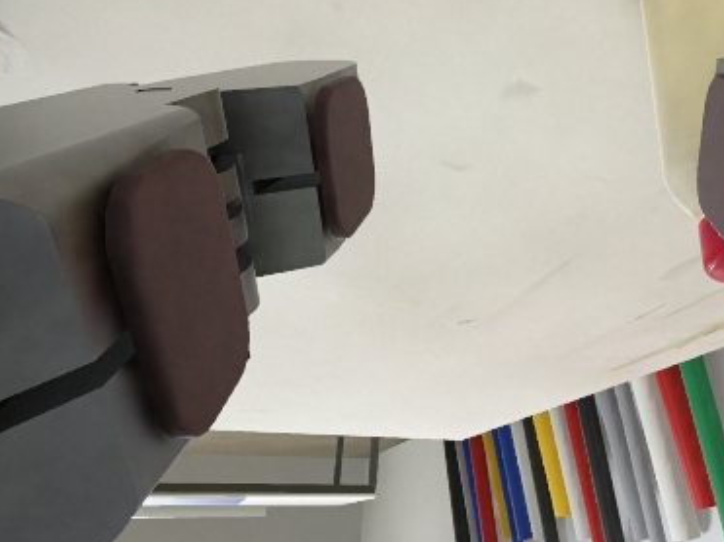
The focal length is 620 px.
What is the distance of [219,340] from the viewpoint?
0.080 m

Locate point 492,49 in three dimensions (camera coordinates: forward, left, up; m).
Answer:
(0.279, -0.061, 0.101)

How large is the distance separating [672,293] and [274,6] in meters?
0.434

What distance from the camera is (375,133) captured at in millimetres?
352

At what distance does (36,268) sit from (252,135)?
60mm

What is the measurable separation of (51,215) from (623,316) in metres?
0.623

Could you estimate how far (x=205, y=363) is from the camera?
2.99 inches

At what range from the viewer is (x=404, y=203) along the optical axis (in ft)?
1.387

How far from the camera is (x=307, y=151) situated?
115mm

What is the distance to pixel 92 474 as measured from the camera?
6.4cm

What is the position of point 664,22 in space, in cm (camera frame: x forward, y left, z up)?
(20.2, -10.7, 8.8)

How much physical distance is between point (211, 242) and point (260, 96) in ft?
0.132

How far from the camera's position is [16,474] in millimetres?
60

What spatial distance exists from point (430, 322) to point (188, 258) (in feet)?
1.953

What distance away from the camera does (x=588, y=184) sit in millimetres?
375

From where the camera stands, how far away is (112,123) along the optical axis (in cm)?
7.5

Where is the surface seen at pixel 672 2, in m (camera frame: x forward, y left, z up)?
(0.199, -0.108, 0.095)
